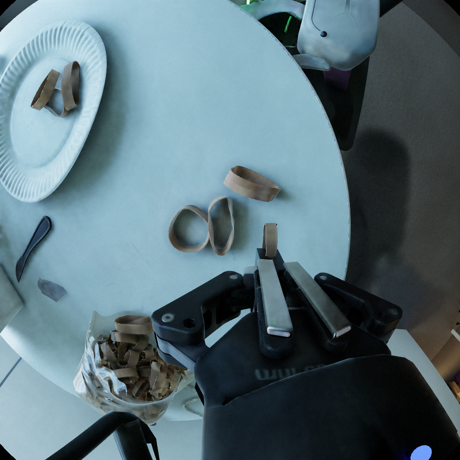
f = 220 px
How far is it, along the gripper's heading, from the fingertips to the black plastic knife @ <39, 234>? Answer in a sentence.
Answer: In the gripper's forward direction, the gap from the tips to the black plastic knife @ <39, 234> measures 4.1 cm.
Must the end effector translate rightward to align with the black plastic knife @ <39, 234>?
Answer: No
